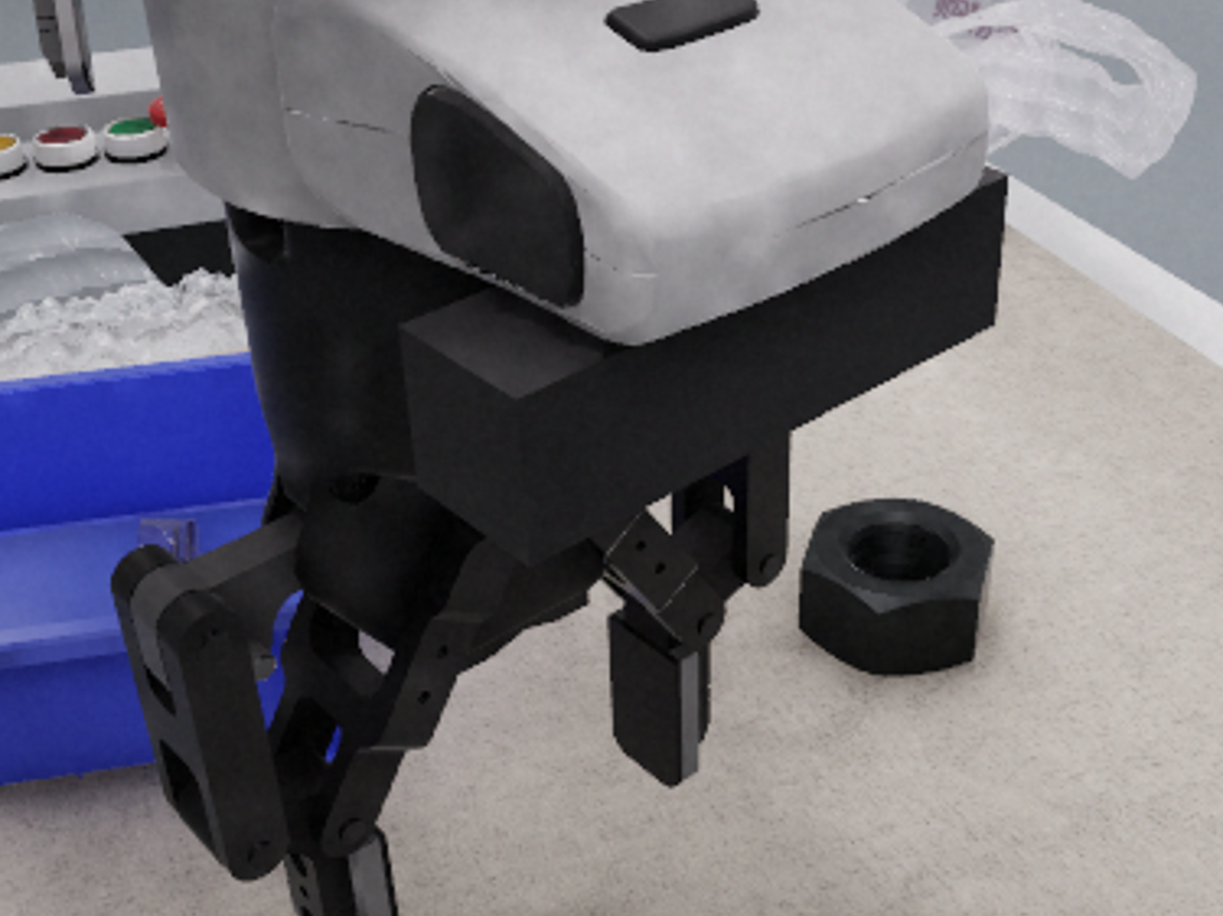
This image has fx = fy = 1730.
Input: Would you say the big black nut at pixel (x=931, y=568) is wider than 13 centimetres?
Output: No.
